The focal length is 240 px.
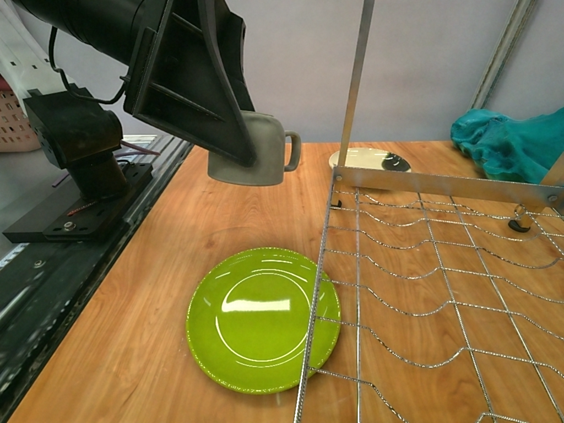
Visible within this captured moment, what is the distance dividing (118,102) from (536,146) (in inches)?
34.06

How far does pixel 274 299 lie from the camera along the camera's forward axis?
26.3 centimetres

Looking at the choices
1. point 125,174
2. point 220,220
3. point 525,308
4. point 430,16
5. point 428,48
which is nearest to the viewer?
point 525,308

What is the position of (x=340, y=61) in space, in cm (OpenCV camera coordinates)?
(13.5, -34.6, 56.2)

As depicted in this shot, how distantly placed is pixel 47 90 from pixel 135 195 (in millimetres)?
179

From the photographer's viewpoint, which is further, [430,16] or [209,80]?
[430,16]

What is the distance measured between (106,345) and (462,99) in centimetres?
84.3

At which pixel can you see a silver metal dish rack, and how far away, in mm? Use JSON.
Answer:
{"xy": [451, 186], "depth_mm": 323}

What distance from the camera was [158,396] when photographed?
0.658 ft

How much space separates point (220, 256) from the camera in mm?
317

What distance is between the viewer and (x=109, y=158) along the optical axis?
14.18 inches

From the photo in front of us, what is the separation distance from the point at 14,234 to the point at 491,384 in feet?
1.853

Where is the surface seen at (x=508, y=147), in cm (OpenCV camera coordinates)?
(38.3, -10.9, 41.2)

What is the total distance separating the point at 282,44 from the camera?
1.774ft

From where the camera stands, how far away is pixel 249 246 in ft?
1.086

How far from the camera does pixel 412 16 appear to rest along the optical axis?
0.513 meters

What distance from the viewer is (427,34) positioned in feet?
1.751

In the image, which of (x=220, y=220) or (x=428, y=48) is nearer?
(x=220, y=220)
